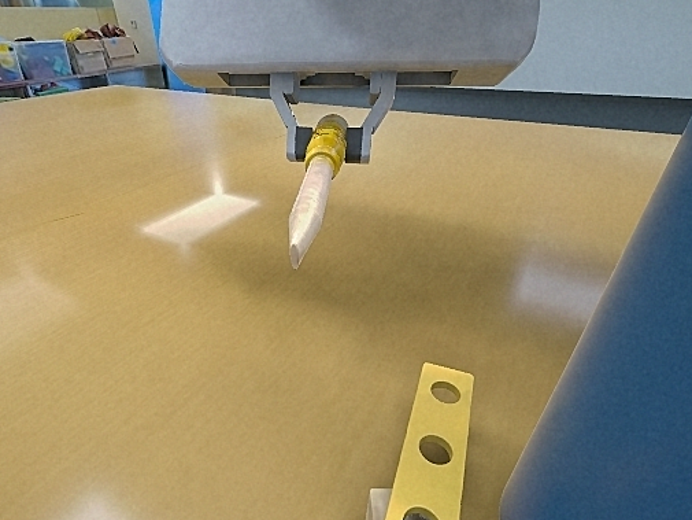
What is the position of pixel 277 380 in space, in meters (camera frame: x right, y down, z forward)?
(-0.041, 0.069, 0.214)

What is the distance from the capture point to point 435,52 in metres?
0.211

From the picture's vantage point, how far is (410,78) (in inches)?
9.45

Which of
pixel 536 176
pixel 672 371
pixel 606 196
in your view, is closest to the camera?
pixel 672 371

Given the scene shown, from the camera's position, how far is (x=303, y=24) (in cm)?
21.1

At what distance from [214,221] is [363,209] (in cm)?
15.9

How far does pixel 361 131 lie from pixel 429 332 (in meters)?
0.132

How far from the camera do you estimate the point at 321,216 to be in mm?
151

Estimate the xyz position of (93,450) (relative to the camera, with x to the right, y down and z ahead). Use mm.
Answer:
(-123, 93, 167)

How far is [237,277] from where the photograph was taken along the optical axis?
30.2 centimetres

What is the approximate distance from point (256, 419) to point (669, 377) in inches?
6.42

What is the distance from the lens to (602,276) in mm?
328

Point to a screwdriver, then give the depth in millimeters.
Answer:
[330, 140], 209 millimeters

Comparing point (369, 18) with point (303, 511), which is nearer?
point (303, 511)

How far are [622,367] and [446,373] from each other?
9.4cm

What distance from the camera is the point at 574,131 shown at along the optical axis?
0.733m

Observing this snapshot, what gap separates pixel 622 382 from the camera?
9.8cm

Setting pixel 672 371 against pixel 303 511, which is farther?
pixel 303 511
